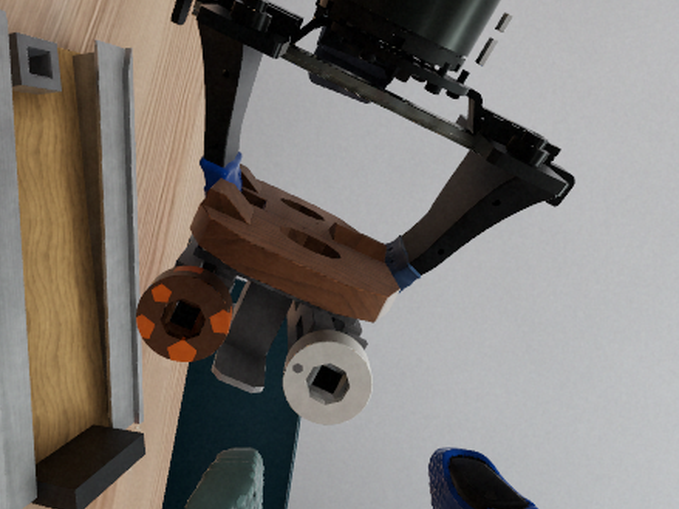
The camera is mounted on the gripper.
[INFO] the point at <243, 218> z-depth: 16.3 cm.
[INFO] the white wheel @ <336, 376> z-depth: 18.8 cm.
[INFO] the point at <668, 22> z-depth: 93.2 cm.
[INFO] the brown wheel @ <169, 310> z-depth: 17.1 cm.
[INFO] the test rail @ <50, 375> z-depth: 29.3 cm.
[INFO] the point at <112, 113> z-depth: 29.7 cm.
